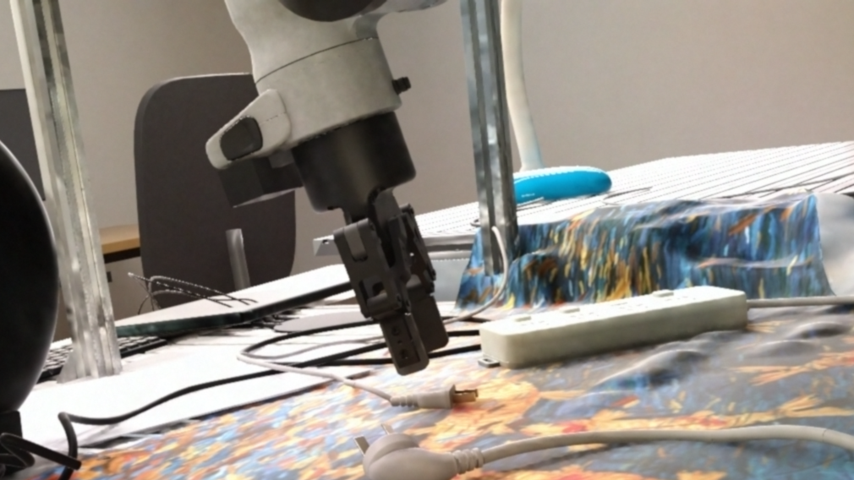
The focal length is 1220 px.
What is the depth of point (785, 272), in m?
1.068
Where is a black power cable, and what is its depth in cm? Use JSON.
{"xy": [71, 437], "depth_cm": 74.8}
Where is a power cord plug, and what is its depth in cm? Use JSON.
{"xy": [395, 456], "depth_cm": 63.3}
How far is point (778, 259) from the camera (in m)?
1.101
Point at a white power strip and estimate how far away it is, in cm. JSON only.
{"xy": [577, 335], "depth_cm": 92.8}
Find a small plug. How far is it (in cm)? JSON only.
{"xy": [448, 402], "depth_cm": 82.1}
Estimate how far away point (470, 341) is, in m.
1.066
